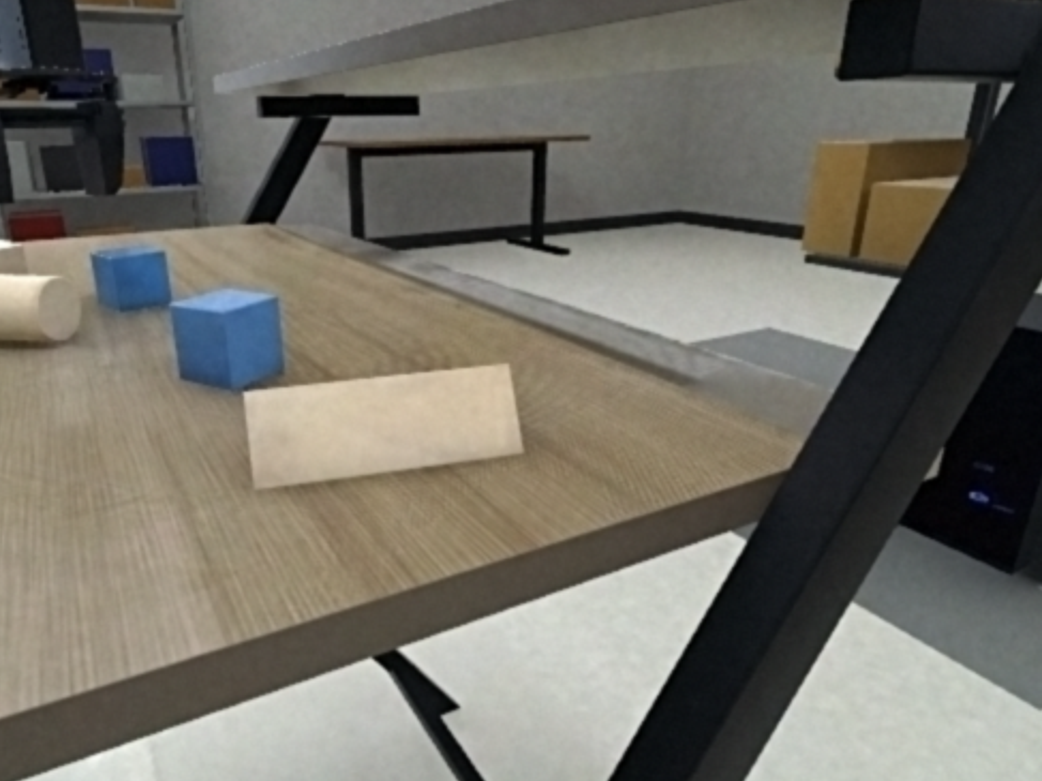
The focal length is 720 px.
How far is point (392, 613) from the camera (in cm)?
15.5
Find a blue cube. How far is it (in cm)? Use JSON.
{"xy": [120, 277], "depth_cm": 38.9}
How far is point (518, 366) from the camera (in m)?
0.295
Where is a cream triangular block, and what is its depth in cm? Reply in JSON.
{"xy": [317, 435], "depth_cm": 20.4}
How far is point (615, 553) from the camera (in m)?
0.182
